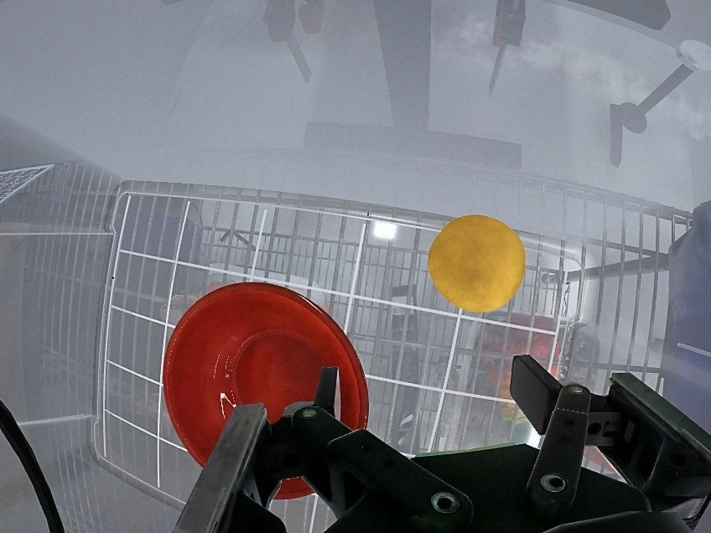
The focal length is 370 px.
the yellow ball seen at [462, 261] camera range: 8.5 inches
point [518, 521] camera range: 2.4 inches
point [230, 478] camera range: 2.8 inches
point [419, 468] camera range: 3.0 inches
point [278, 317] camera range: 10.9 inches
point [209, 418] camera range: 10.5 inches
